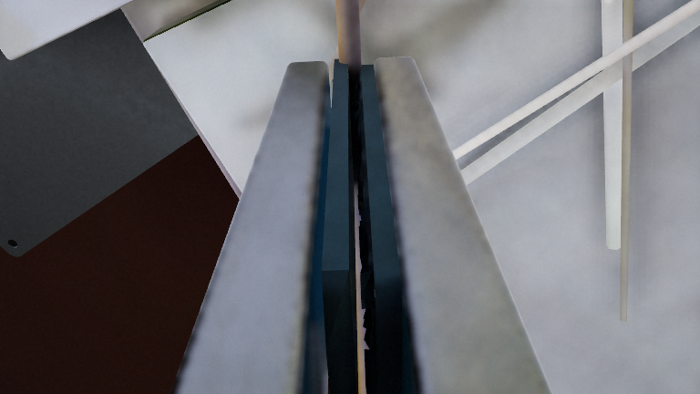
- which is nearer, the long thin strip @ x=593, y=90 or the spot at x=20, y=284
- the long thin strip @ x=593, y=90
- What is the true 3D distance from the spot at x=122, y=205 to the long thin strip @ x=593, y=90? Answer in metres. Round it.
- 1.06 metres
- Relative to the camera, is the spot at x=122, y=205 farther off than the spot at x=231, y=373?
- yes
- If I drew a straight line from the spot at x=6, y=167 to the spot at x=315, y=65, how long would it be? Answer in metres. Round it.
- 0.73 metres
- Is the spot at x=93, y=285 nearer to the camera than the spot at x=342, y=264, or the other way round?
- the spot at x=342, y=264
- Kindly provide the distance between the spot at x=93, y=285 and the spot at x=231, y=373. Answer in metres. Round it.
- 1.26 metres
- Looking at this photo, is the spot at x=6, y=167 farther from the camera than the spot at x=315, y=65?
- yes
